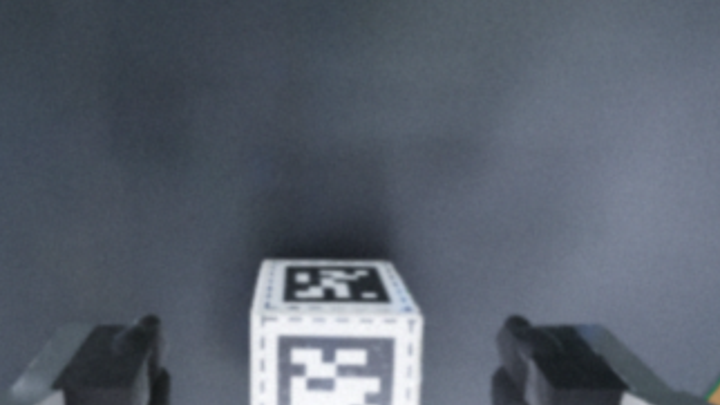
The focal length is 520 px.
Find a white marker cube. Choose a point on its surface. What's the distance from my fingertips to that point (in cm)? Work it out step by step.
Where the fingertips would meet: at (331, 364), depth: about 8.2 cm
White marker cube: at (334, 354), depth: about 8.8 cm
Ahead = object depth - fingertip depth = 8.8 - 8.2 = 0.6 cm
Right of the fingertips: about 0.1 cm
Down from the fingertips: about 0.1 cm
Total distance = sqrt(ahead^2 + right^2 + down^2) = sqrt(0.6^2 + 0.1^2 + 0.1^2) = 0.6 cm
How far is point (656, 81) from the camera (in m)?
0.113
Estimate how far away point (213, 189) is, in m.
0.116
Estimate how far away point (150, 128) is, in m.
0.114
